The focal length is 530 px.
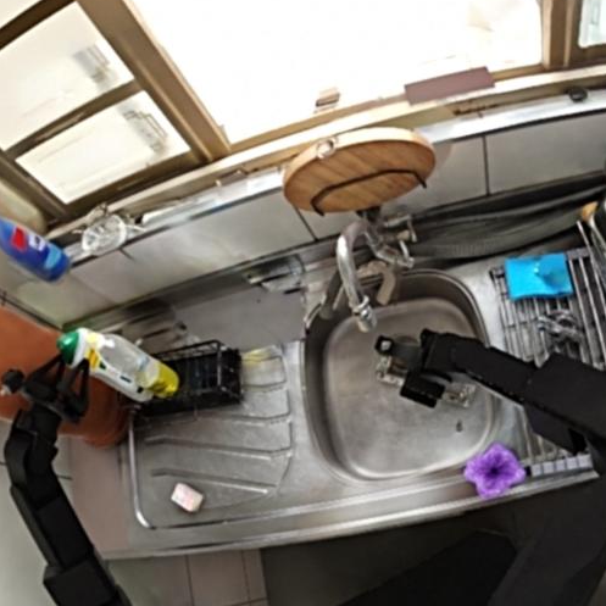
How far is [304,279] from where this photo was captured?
103.9 centimetres

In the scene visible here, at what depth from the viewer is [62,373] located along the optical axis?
0.851 meters

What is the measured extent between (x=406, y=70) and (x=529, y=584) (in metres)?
0.771

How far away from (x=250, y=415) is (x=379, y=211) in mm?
437

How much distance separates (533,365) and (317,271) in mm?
494

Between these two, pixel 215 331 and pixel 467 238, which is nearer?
pixel 467 238

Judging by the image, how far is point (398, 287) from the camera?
99.5 cm

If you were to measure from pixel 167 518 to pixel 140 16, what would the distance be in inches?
33.41

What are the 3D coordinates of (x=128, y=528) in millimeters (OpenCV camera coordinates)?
(-370, 438, 972)

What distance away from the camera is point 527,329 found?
839 millimetres

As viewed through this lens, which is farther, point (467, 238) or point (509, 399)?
point (467, 238)

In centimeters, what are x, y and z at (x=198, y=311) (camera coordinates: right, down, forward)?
(-22.2, 1.6, 110.7)

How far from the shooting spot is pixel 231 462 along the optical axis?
94.7 cm

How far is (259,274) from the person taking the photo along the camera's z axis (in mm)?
1063

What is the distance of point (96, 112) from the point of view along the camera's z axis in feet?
2.485

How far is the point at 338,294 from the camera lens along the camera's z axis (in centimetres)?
92.0

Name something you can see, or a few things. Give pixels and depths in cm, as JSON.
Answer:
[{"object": "blue cleaner bottle", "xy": [55, 263], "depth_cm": 92.8}, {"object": "round wooden cutting board", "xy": [340, 154], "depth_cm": 68.4}, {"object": "black wire caddy", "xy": [215, 377], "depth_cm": 102.7}]

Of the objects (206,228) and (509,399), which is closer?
(509,399)
